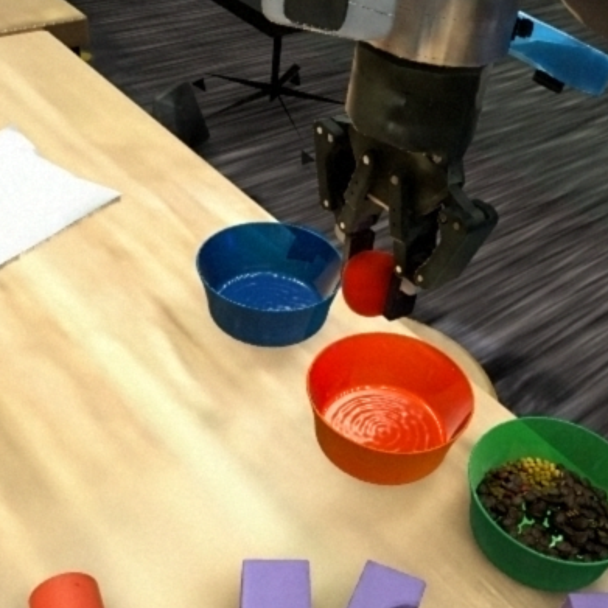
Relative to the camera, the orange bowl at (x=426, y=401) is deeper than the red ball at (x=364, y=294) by 0.11 m.
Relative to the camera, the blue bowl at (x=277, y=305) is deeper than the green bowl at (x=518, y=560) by 0.21 m.
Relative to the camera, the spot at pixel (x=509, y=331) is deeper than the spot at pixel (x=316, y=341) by 1.58 m.
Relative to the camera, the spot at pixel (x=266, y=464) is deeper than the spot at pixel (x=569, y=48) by 0.14 m.
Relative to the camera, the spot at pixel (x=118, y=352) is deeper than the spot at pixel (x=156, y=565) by 0.14 m.
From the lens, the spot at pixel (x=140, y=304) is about 0.71 m away.
